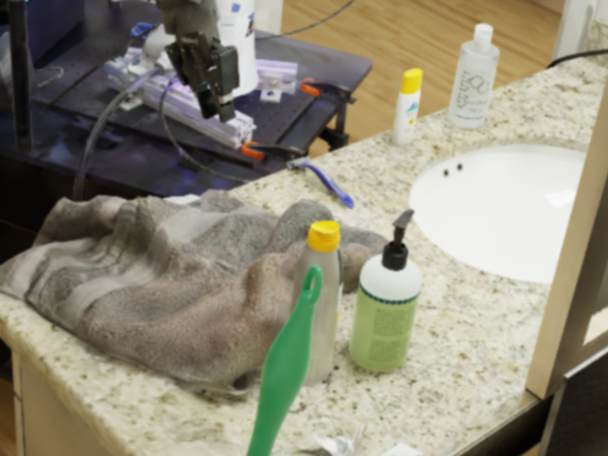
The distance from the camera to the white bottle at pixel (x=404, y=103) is 1.65 m.
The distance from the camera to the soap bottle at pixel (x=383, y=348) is 1.25 m.
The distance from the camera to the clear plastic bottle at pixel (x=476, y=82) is 1.71 m.
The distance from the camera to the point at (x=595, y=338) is 1.16 m.
